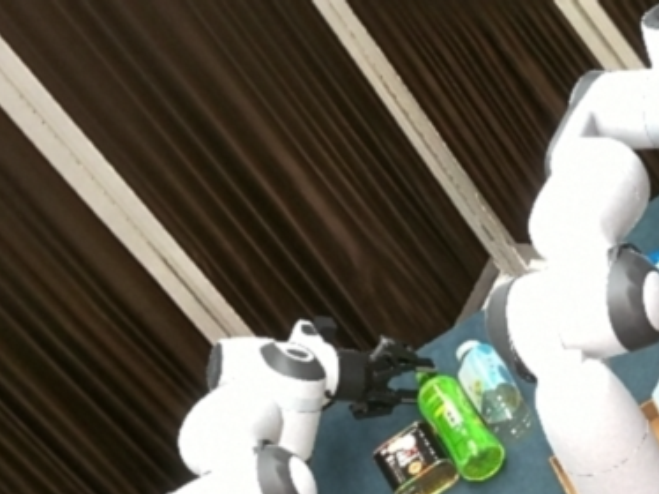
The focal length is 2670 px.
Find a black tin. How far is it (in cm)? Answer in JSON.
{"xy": [430, 475], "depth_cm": 376.0}
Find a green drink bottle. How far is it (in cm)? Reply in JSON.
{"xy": [469, 429], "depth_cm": 373.8}
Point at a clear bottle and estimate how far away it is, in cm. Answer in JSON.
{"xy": [494, 399], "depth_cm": 375.0}
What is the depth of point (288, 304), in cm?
425.3
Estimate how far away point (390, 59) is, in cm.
431.4
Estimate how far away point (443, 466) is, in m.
3.758
